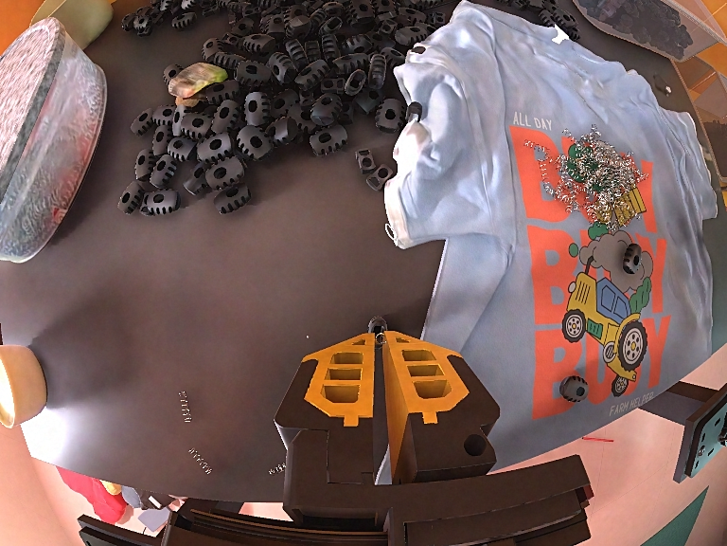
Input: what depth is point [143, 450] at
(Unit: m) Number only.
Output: 0.157
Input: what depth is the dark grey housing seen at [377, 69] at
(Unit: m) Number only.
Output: 0.149
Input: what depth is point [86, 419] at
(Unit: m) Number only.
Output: 0.157
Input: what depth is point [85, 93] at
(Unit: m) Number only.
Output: 0.134
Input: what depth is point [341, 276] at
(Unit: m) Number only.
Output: 0.167
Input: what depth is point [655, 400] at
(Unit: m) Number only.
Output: 0.283
